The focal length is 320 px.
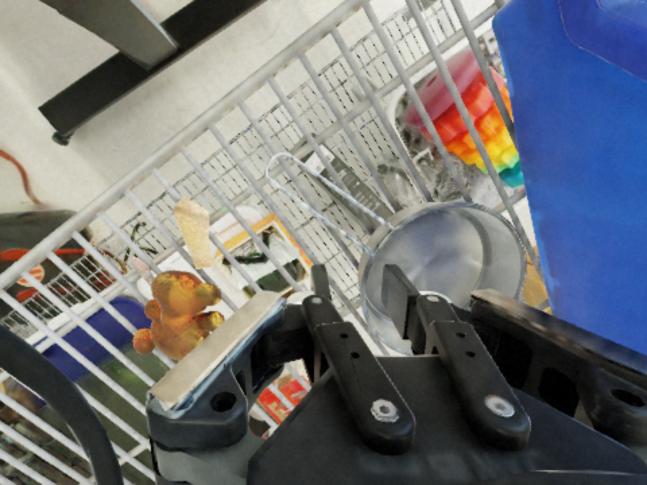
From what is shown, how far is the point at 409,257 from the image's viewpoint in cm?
21.2

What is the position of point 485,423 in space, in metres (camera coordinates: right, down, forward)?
(0.034, 0.038, 0.071)

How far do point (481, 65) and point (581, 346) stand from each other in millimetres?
153

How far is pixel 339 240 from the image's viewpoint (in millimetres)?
202

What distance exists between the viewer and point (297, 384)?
1.664 feet

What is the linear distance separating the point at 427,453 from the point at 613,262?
0.15 meters

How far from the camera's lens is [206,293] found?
0.554 feet

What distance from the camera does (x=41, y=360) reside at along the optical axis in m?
0.06

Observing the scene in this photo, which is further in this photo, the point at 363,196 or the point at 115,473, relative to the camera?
the point at 363,196

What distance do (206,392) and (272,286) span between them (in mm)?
540

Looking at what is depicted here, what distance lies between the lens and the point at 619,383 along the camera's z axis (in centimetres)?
9.1

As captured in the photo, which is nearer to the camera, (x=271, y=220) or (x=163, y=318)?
(x=163, y=318)

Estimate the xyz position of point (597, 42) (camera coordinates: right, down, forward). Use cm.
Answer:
(8.8, -6.5, 11.3)

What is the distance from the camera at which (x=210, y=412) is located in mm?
71

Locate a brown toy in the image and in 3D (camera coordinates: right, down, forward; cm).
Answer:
(170,306), at (-8.3, 3.5, 16.9)

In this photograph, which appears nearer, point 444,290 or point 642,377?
point 642,377

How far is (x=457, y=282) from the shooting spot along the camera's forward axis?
224 millimetres

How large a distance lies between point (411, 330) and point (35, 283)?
8.26 inches
